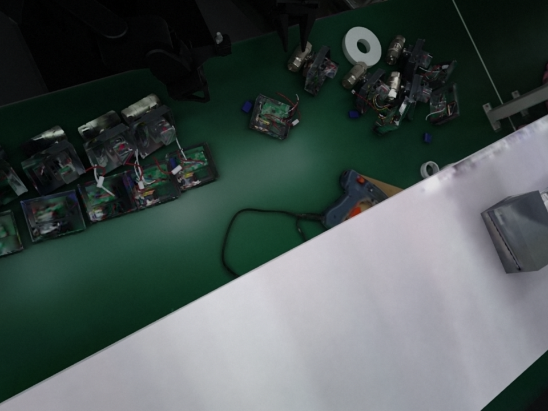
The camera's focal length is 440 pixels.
How far back from the spot at pixel 100,204 is the spot at pixel 177,17 along the optical axis? In inches, please. Leave out the unit. 28.9
Estimate the true distance between the grey box at 511,228 and the valve assembly at 414,58. In inches, please. Leave out the unit. 28.1
What's the camera's distance to the grey box at 511,228? In inches, please. Leave out the unit. 22.9
Please give distance of the spot at pixel 96,72 from the clear plastic case at 99,207. In inches, please. Leave out the unit. 30.7
